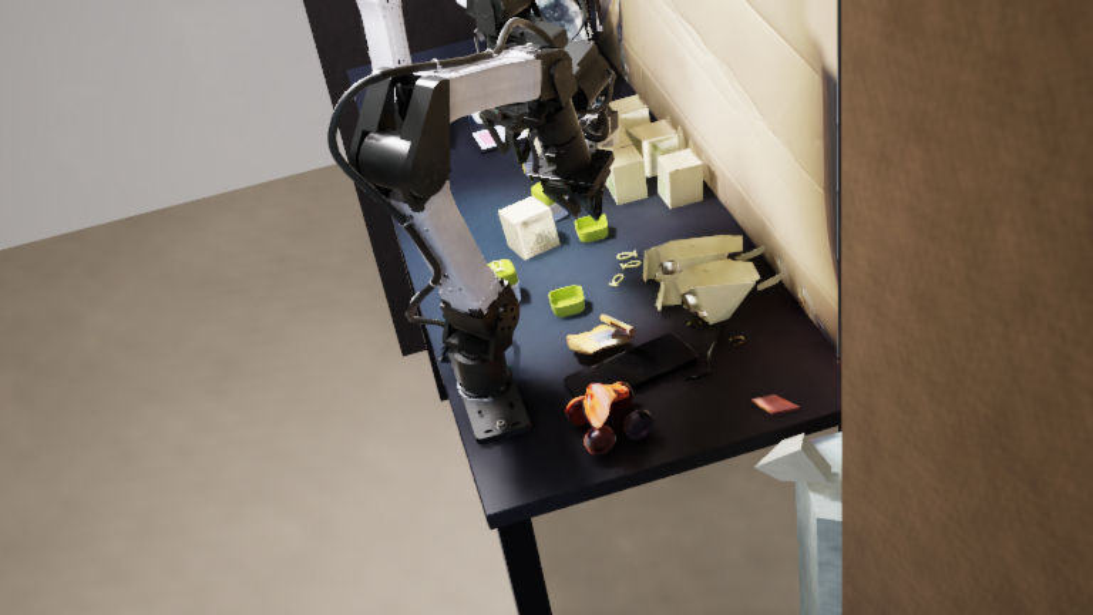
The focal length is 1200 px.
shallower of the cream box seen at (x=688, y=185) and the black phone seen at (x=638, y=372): the black phone
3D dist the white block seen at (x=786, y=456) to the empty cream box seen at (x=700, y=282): 32 cm
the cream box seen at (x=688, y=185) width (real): 7 cm
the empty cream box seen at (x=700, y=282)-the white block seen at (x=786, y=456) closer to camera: the white block
